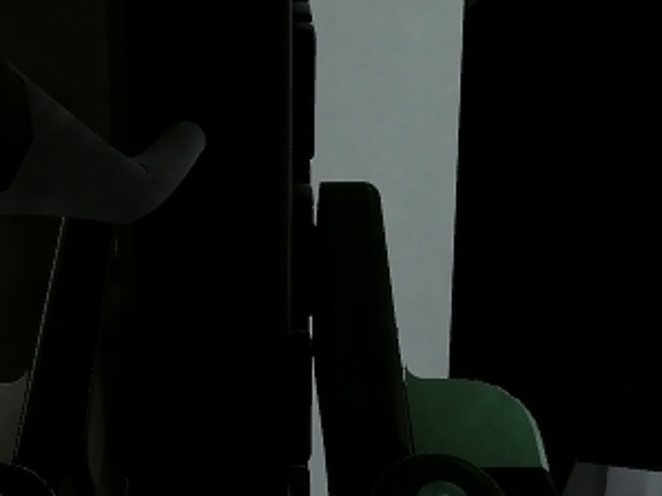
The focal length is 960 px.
Tell me the distance between the spot at pixel (627,60) and the spot at pixel (224,490). Use centimetres.
Answer: 69.9
is the camera less than 8 cm away from the spot at pixel (136,448)
Answer yes or no.
Answer: No
How much more depth does the spot at pixel (224,490) have than the spot at pixel (58,138), in centimetres?
Answer: 7.9
What's the distance to the spot at pixel (627,60) from the camera position, in centimetres?
Answer: 73.9
The spot at pixel (514,21): how much farther than the spot at pixel (78,49), in centimetres?
Answer: 58.4
The spot at pixel (337,153) is how far from the camera, in centimetres?
Answer: 27.3
